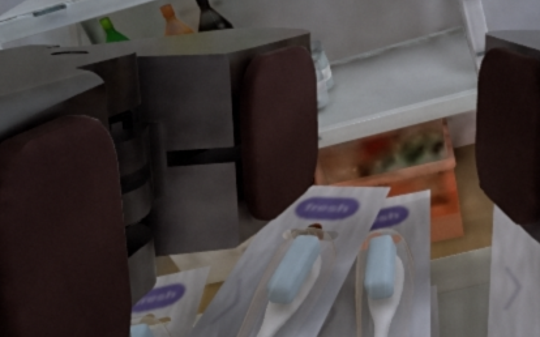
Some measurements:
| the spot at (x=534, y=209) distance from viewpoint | 10.8 centimeters |
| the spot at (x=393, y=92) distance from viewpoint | 182.5 centimeters |
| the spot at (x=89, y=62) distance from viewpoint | 9.2 centimeters |
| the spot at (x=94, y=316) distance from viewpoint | 7.7 centimeters |
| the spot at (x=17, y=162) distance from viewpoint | 6.3 centimeters |
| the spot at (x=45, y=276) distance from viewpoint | 6.7 centimeters |
